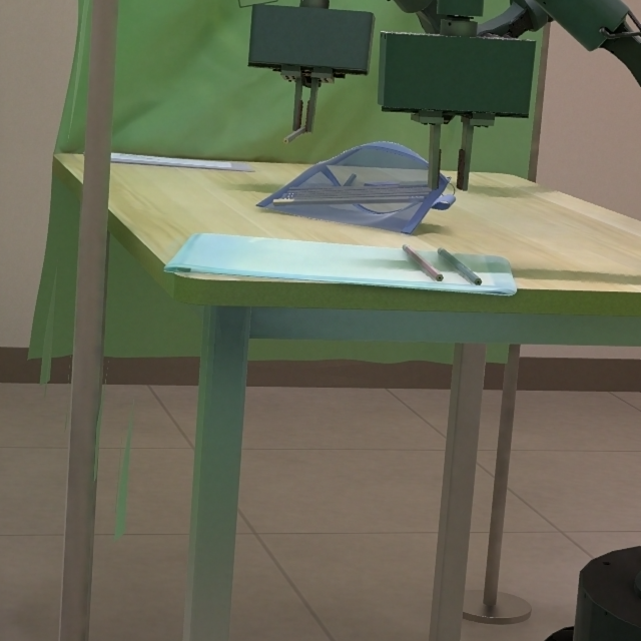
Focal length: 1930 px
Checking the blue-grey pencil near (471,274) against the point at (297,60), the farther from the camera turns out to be the point at (297,60).
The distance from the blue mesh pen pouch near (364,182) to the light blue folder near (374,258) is 0.3 m.
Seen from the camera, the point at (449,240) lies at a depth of 2.2 m.
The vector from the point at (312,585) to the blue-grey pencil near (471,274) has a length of 1.5 m.
